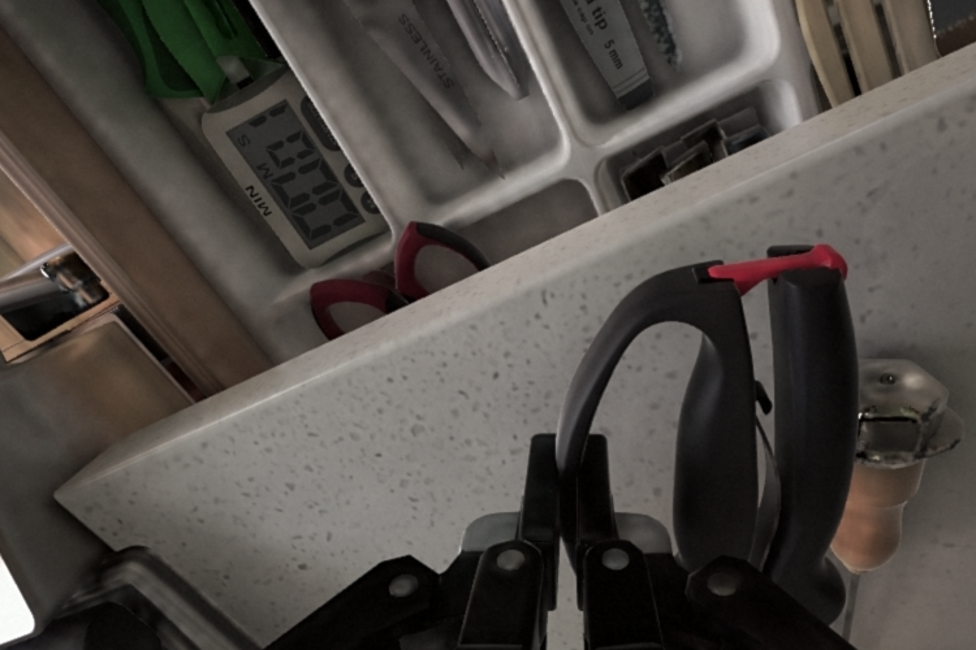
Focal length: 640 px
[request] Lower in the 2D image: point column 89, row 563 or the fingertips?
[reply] point column 89, row 563
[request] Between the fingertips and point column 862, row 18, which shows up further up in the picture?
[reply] point column 862, row 18
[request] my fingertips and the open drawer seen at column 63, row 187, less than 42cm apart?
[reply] yes
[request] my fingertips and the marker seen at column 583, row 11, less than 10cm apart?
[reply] no
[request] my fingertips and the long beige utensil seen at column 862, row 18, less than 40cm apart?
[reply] yes
